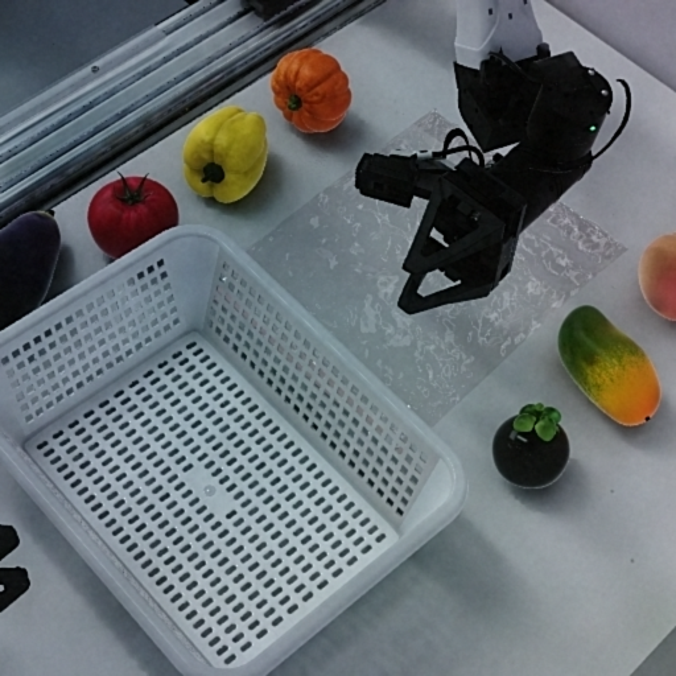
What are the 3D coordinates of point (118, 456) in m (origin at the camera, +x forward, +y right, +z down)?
(1.120, -0.183, 0.099)

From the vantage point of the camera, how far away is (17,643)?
1.028 meters

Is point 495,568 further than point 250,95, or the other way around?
point 250,95

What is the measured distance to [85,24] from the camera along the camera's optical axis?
1401 mm

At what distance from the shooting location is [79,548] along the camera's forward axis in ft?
3.157

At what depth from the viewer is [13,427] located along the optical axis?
1106mm

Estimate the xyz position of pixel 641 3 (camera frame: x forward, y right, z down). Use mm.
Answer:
(1394, 315, -347)

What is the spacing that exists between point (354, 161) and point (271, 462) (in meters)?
0.354

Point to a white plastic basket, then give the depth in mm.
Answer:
(437, 485), 1036 mm

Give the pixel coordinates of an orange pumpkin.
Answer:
[305, 77]

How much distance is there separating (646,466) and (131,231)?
0.495m

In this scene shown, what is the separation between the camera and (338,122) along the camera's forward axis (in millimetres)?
1324

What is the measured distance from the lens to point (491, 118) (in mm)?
1123

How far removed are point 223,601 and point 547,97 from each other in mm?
468

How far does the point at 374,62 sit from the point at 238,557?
1.924 feet

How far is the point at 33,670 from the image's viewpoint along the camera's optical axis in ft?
3.336

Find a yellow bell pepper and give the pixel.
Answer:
(222, 168)

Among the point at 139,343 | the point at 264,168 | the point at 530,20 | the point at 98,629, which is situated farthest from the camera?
the point at 264,168

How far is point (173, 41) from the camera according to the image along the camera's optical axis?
139.5 cm

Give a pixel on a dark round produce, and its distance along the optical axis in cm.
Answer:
[538, 456], 108.7 cm

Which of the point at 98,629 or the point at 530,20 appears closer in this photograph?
the point at 98,629
